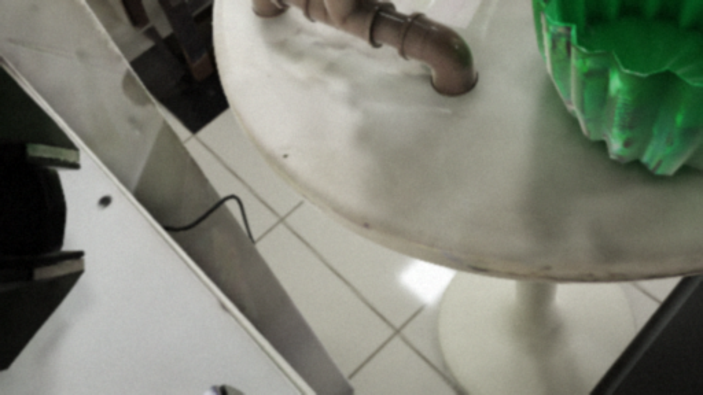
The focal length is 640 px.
Prompt: If I'm looking through this camera, how far away is the brown pipe stand at <418, 45>? Roughly is fine.
Response: 44 cm.

Prompt: what depth is the surface at <661, 373> at
Roughly is fine.
Response: 94 cm.

Prompt: The surface at <356, 19> to the surface at <569, 107>, how far? Roughly is fine.
Response: 16 cm.

Prompt: Let me know the depth of the surface at <569, 107>. Roughly is fine.
Response: 41 cm.

